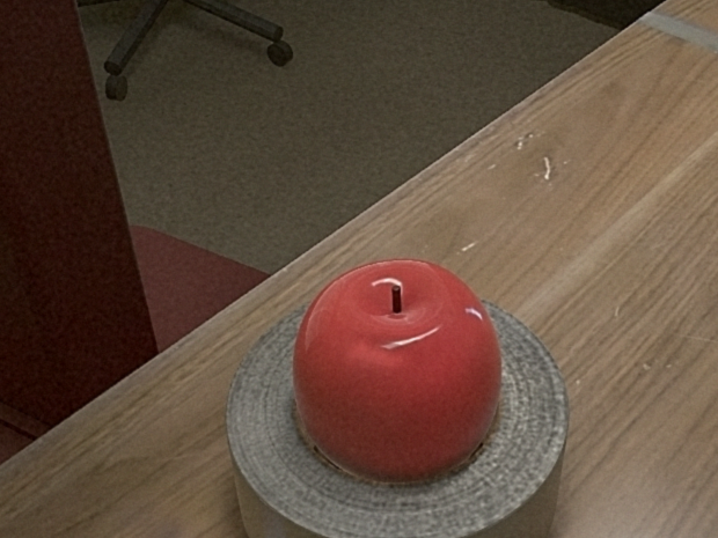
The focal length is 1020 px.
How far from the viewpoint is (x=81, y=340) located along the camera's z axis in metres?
1.062

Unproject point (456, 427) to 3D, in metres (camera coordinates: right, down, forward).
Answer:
(0.034, 0.055, 0.354)

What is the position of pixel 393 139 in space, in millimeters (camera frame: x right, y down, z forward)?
(70, -266, 2092)

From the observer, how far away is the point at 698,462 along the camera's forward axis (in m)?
0.424

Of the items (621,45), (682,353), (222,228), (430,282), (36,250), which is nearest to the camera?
(430,282)

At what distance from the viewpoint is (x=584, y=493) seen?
1.363 ft

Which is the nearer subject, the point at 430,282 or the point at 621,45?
the point at 430,282

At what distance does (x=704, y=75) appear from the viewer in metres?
0.644

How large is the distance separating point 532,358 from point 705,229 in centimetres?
18.1

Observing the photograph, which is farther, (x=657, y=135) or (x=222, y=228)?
(x=222, y=228)

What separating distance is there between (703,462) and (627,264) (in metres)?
0.124

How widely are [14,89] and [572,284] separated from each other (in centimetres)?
55.7

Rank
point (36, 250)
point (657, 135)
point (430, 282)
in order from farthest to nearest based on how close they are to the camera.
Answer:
point (36, 250), point (657, 135), point (430, 282)

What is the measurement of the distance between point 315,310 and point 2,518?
160 millimetres

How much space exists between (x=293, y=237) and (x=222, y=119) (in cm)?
42.1

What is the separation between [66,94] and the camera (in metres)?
0.923

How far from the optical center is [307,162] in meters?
2.042

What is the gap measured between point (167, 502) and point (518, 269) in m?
0.206

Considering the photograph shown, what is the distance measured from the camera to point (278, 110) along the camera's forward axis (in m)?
2.183

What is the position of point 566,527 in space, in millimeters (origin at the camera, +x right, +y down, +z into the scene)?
(82, 102, 404)

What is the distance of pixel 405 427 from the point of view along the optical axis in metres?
0.347

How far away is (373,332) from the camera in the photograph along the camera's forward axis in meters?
0.348
